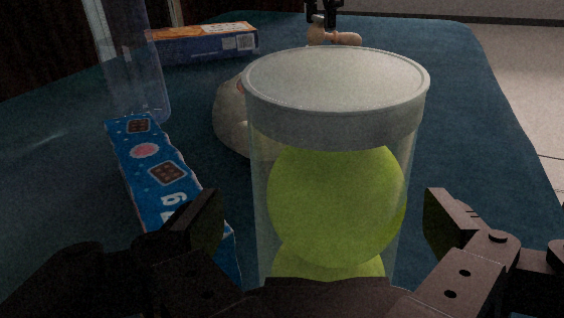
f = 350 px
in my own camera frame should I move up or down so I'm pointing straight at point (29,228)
Shift down.
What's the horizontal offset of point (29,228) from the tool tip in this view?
My estimate is 243 millimeters to the left.
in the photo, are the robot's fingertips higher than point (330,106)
No.
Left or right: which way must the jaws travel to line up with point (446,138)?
Hmm, right.
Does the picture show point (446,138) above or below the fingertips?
Point (446,138) appears above the fingertips in the picture.
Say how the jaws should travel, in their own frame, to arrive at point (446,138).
You'd move 152 millimeters to the right, 36 millimeters down and 259 millimeters forward.
